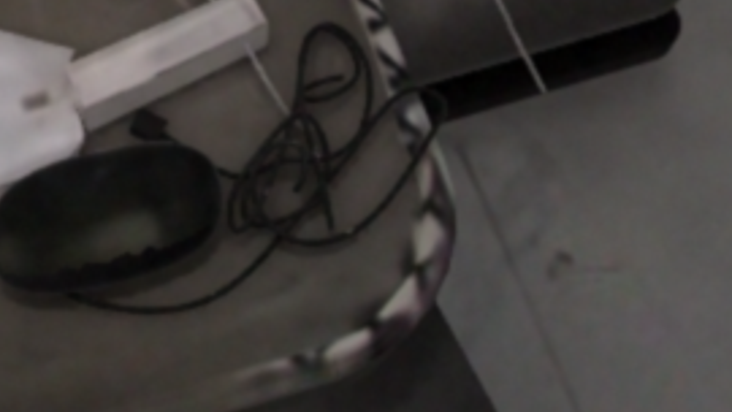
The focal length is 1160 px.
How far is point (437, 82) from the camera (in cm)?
106.0
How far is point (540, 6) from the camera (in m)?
1.01
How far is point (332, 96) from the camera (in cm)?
62.8
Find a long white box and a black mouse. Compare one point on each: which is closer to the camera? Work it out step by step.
Long white box: at (136, 82), depth ≈ 61.6 cm
Black mouse: at (101, 199), depth ≈ 55.8 cm
Compare the depths: 55.8 < 61.6
Closer: black mouse
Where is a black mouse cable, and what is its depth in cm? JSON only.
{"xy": [248, 218], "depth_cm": 58.8}
